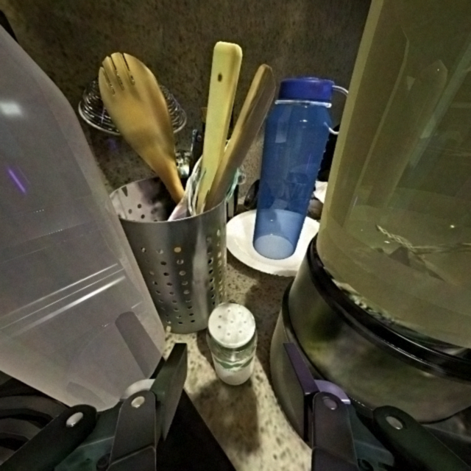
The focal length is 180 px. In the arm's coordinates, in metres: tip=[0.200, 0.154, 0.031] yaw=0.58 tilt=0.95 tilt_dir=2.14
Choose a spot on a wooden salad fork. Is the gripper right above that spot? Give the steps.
Wooden salad fork: pixel (147, 118)
Spot straight below the gripper: (232, 406)
Gap right in the image: about -0.086 m
Gap up in the image: about 0.155 m
Image right, in the arm's axes = (cos(yaw), sin(yaw)) = (cos(0.58), sin(0.58)) = (0.836, 0.548)
Image up, in the arm's axes = (-sin(yaw), cos(yaw)) = (-0.548, 0.836)
Move = gap right * image right + gap up * image up = -0.086 * (0.836, 0.548) + 0.155 * (-0.548, 0.836) = (-0.157, 0.082) m
Target = tip + move = (0.200, 0.154) + (-0.157, 0.082) = (0.043, 0.236) m
Length of the move = sqrt((-0.157)^2 + 0.082^2) = 0.177 m
Lined up (within 0.02 m)? 0.177 >= 0.02, so no
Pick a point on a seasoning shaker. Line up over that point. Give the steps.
Seasoning shaker: pixel (235, 371)
Spot straight below the gripper: (232, 406)
Gap right in the image: about 0.002 m
Gap up in the image: about 0.014 m
Image right, in the arm's axes = (cos(yaw), sin(yaw)) = (cos(0.58), sin(0.58)) = (0.836, 0.548)
Image up, in the arm's axes = (-sin(yaw), cos(yaw)) = (-0.548, 0.836)
Move = gap right * image right + gap up * image up = 0.002 * (0.836, 0.548) + 0.014 * (-0.548, 0.836) = (-0.006, 0.013) m
Target = tip + move = (0.200, 0.154) + (-0.006, 0.013) = (0.194, 0.167) m
Length of the move = sqrt((-0.006)^2 + 0.013^2) = 0.014 m
Lined up before the move (within 0.02 m)? 0.014 < 0.02, so yes
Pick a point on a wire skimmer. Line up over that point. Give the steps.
Wire skimmer: pixel (89, 89)
Spot straight below the gripper: (232, 406)
Gap right in the image: about -0.186 m
Gap up in the image: about 0.240 m
Image right, in the arm's axes = (cos(yaw), sin(yaw)) = (cos(0.58), sin(0.58)) = (0.836, 0.548)
Image up, in the arm's axes = (-sin(yaw), cos(yaw)) = (-0.548, 0.836)
Move = gap right * image right + gap up * image up = -0.186 * (0.836, 0.548) + 0.240 * (-0.548, 0.836) = (-0.287, 0.099) m
Target = tip + move = (0.200, 0.154) + (-0.287, 0.099) = (-0.087, 0.253) m
Length of the move = sqrt((-0.287)^2 + 0.099^2) = 0.304 m
Lined up before the move (within 0.02 m)? 0.304 >= 0.02, so no
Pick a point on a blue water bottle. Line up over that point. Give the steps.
Blue water bottle: pixel (288, 165)
Spot straight below the gripper: (232, 406)
Gap right in the image: about 0.074 m
Gap up in the image: about 0.219 m
Image right, in the arm's axes = (cos(yaw), sin(yaw)) = (cos(0.58), sin(0.58)) = (0.836, 0.548)
Image up, in the arm's axes = (-sin(yaw), cos(yaw)) = (-0.548, 0.836)
Move = gap right * image right + gap up * image up = 0.074 * (0.836, 0.548) + 0.219 * (-0.548, 0.836) = (-0.058, 0.224) m
Target = tip + move = (0.200, 0.154) + (-0.058, 0.224) = (0.142, 0.378) m
Length of the move = sqrt((-0.058)^2 + 0.224^2) = 0.231 m
Lined up before the move (within 0.02 m)? 0.231 >= 0.02, so no
